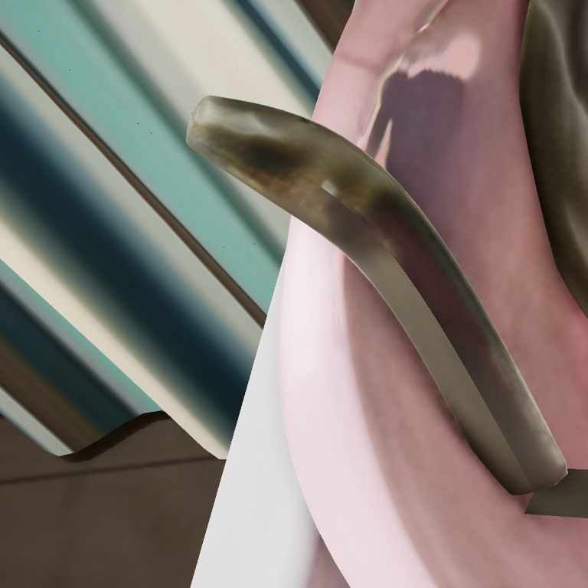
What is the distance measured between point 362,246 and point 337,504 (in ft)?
0.22

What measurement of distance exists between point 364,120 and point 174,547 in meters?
1.14

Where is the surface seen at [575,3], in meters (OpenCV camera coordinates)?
(0.080, -0.082, 0.515)

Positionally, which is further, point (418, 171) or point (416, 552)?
point (418, 171)

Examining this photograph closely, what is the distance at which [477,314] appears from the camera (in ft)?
1.54

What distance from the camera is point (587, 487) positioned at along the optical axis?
49.9 centimetres

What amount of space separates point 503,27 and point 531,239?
6.6cm

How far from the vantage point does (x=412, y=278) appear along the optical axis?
1.522ft

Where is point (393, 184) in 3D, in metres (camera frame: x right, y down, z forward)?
(0.025, -0.028, 0.458)

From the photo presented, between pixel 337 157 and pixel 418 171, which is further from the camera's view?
pixel 418 171

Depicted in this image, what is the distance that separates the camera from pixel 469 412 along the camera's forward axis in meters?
0.48

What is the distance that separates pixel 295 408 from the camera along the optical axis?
0.47 m

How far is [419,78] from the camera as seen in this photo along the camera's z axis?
511 mm

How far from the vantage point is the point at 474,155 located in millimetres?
528

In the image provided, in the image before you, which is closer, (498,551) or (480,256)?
(498,551)

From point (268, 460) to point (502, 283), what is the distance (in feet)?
0.33

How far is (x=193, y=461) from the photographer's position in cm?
164.1
